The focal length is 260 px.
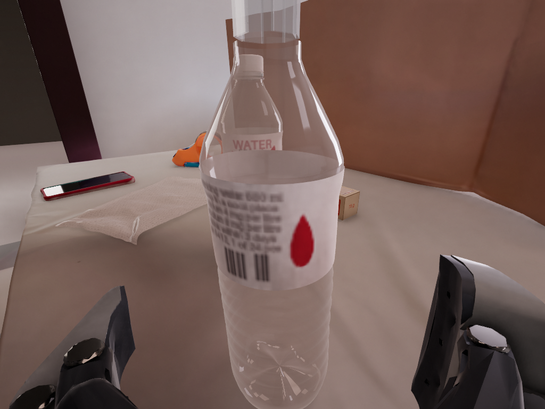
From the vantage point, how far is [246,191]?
9.8 centimetres

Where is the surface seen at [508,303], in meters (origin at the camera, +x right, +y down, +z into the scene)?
(0.058, 0.025, 0.064)

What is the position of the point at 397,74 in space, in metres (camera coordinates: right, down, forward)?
(0.272, -0.282, 0.560)

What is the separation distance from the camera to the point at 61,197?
519 mm

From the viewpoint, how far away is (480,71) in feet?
1.511

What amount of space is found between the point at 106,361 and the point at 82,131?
1313mm

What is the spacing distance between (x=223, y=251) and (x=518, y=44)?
58.7cm

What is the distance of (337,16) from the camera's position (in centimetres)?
62.9

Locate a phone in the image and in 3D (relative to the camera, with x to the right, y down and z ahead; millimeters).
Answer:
(80, 187), at (-410, -36, 551)

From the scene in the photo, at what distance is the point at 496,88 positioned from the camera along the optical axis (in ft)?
1.483

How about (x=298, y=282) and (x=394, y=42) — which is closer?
(x=298, y=282)

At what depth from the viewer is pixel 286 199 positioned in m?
0.099

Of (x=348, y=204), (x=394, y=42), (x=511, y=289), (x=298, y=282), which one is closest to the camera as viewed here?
(x=511, y=289)

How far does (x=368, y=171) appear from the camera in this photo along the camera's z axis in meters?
0.676

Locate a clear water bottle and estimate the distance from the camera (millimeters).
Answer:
(291, 231), 106 millimeters

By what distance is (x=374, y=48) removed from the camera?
0.581 m

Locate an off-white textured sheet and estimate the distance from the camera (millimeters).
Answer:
(175, 196), 515 millimeters

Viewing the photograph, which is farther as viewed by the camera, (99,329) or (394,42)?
(394,42)

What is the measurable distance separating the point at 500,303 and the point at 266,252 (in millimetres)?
75
